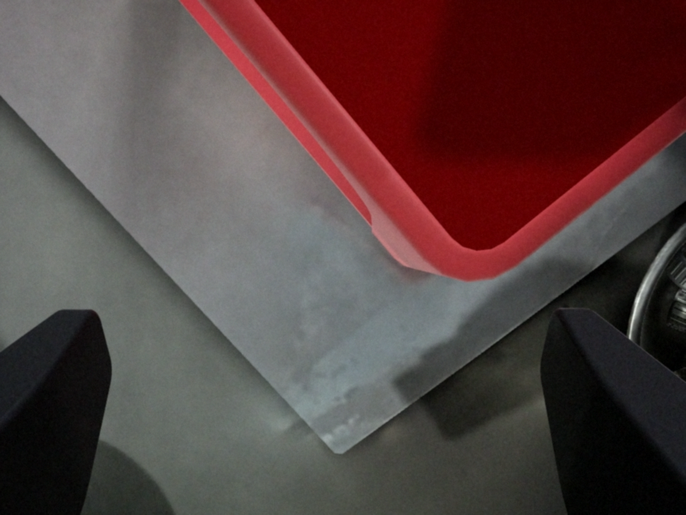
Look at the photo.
Query: pixel (240, 464) or pixel (536, 40) nearer to camera
A. pixel (536, 40)
B. pixel (240, 464)
Result: A.
Query: What is the Euclidean distance between pixel (543, 63) and pixel (5, 1)?
A. 126 cm
B. 38 cm
C. 229 cm
D. 69 cm
Result: B.
Query: Distance from camera to pixel (362, 495) minus distance to pixel (543, 63): what is it?
A. 18 cm
B. 32 cm
C. 56 cm
D. 99 cm
Result: B.
Query: Need to know how much deeper pixel (5, 1) is than pixel (587, 121).
A. 40 cm
B. 24 cm
Result: B.
Query: How far is pixel (682, 328) from where the picture was taken?
A. 46 cm
B. 71 cm
C. 109 cm
D. 169 cm
Result: A.
